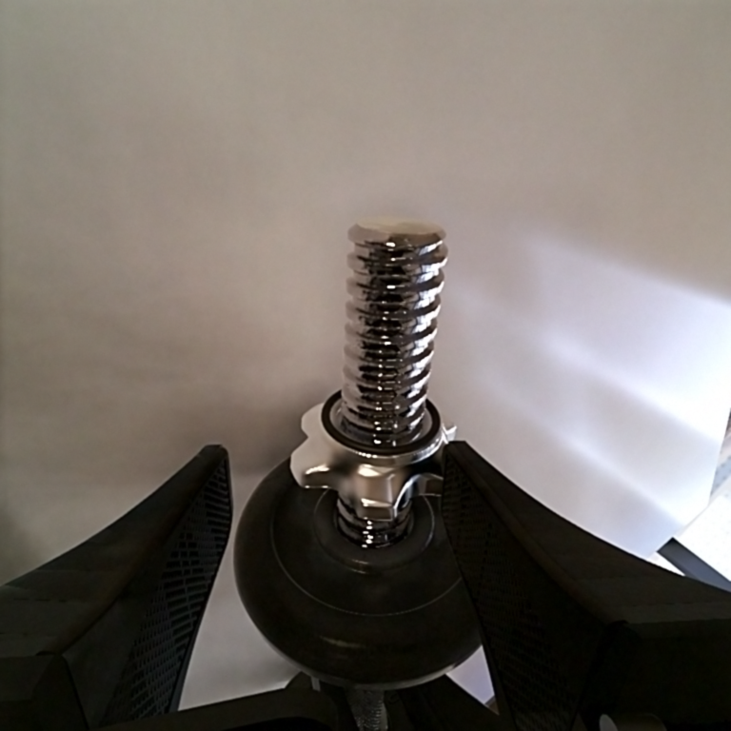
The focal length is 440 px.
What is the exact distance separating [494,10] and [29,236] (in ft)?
0.49

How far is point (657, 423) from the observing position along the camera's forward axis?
0.34 meters

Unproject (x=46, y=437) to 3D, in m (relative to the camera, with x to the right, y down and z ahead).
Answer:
(-0.097, 0.022, 0.134)

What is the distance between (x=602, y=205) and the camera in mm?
200

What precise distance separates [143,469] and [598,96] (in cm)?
22.1

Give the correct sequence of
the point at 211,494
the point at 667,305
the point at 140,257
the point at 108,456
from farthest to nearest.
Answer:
1. the point at 667,305
2. the point at 108,456
3. the point at 140,257
4. the point at 211,494

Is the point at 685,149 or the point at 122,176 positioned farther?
the point at 685,149

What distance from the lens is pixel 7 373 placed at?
0.398 ft

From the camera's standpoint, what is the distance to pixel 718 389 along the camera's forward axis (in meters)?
0.37

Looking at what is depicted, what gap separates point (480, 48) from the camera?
141mm

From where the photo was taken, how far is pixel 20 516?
0.14 metres

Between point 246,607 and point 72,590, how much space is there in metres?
0.08

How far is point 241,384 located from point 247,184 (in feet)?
0.22

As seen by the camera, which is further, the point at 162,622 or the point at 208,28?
the point at 208,28

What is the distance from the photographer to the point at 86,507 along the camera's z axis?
151 mm

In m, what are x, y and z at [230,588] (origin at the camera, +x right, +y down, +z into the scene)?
(-0.062, 0.103, 0.203)

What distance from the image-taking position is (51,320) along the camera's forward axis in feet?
0.40
